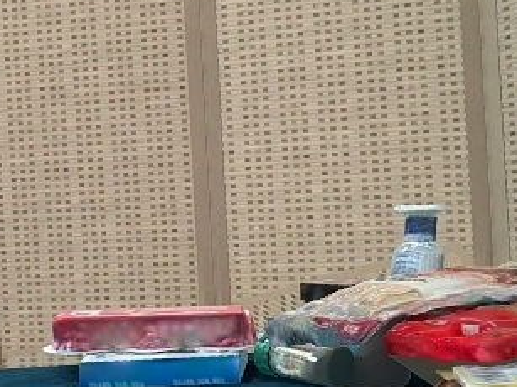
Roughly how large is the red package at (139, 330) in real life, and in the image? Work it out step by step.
Actual size ≈ 19.6 cm
Edges: (54, 333), (254, 328)
Size in pixels = √((254 - 54)² + (333 - 328)²) = 200 px
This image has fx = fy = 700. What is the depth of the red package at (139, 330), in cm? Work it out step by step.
Distance = focal length × actual size / size in pixels = 700 × 19.6 / 200 = 68.6 cm
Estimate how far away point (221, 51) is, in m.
1.39
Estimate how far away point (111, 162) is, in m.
1.44
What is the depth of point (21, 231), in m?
1.48
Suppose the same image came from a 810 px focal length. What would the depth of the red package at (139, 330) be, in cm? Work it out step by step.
Distance = focal length × actual size / size in pixels = 810 × 19.6 / 200 = 79.4 cm
